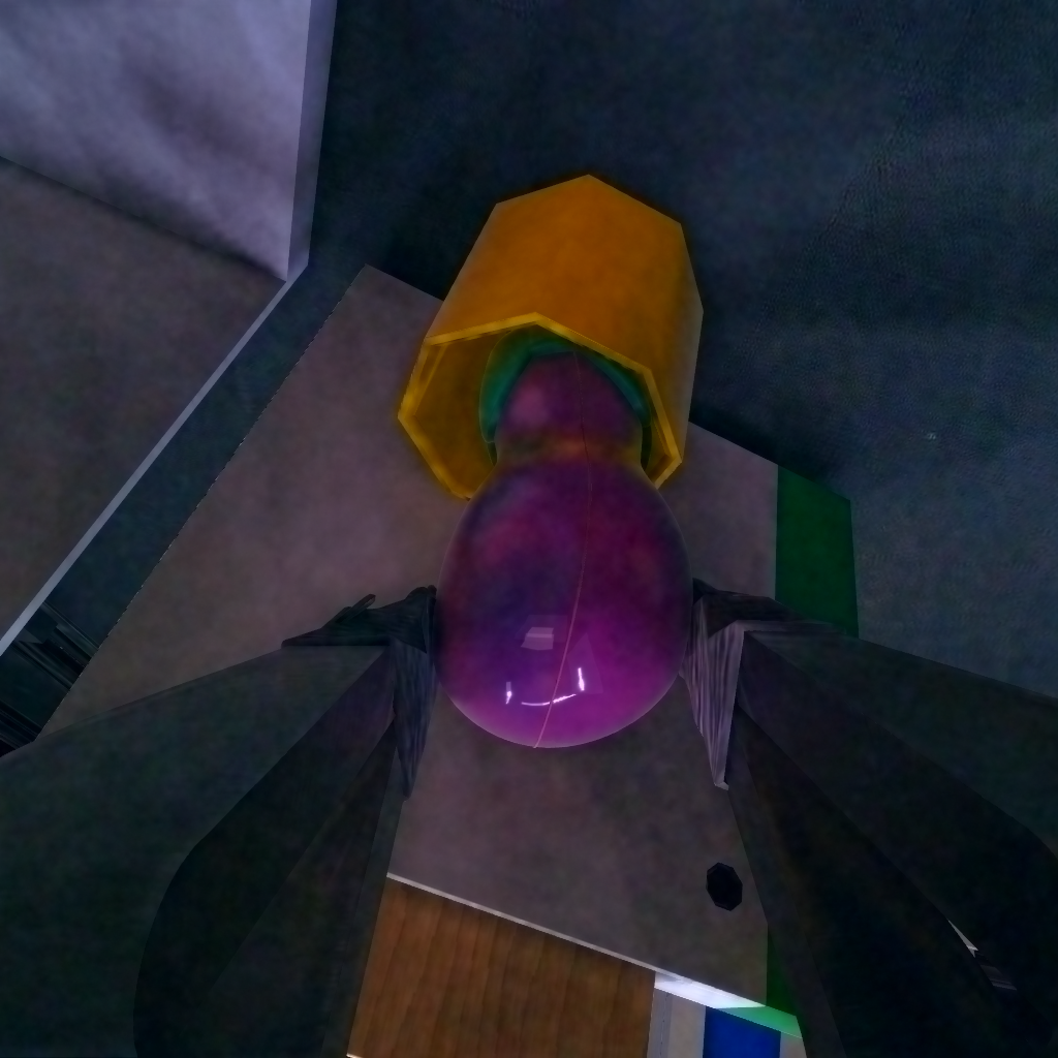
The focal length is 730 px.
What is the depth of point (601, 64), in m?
0.145
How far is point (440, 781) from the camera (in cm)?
12.0
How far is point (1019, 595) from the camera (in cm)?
23.2
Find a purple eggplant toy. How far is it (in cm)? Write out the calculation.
Position in the image: (566, 437)
Edges: (459, 519), (691, 570)
Span in pixels = √((691 - 459)² + (570 - 519)²) = 238 px
True span ≈ 3.3 cm
Distance from the camera = focal length × true span / span in pixels = 730 × 3.3 / 238 = 10.1 cm
